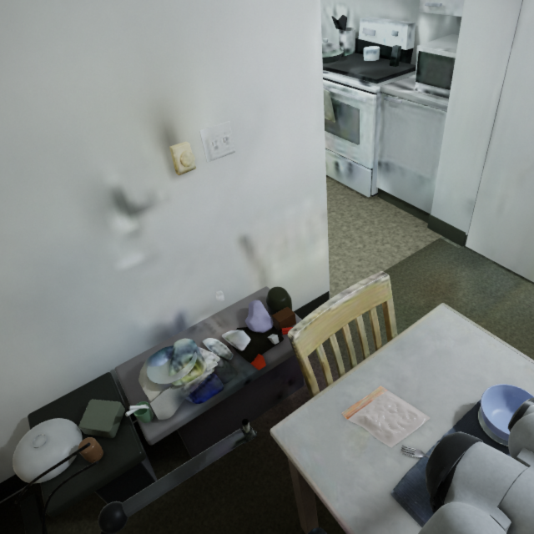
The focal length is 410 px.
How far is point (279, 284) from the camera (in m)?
2.15
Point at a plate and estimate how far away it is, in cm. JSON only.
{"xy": [163, 372], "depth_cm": 154.7}
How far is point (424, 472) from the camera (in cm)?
102.2
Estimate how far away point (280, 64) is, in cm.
153.5
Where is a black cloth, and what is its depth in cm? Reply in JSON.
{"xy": [258, 342], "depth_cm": 176.2}
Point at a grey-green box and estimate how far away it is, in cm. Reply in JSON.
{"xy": [108, 419], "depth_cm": 150.2}
